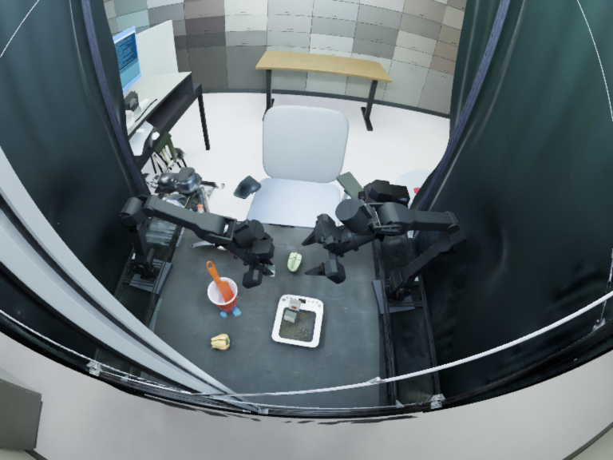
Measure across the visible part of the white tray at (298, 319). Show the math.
Actual size: about 15.3 cm
Edges: (276, 316), (321, 324)
Apparent size = sqrt((321 - 276)^2 + (324 - 316)^2) = 46 px
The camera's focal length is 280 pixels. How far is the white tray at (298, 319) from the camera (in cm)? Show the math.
Distance from the camera = focal length * actual size / apparent size = 280 * 15.3 / 46 = 93.1 cm
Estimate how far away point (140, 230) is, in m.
0.741
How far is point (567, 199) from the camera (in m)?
0.377
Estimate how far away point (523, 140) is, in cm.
51.1
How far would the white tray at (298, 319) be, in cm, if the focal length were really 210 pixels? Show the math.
Distance from the camera = focal length * actual size / apparent size = 210 * 15.3 / 46 = 69.8 cm
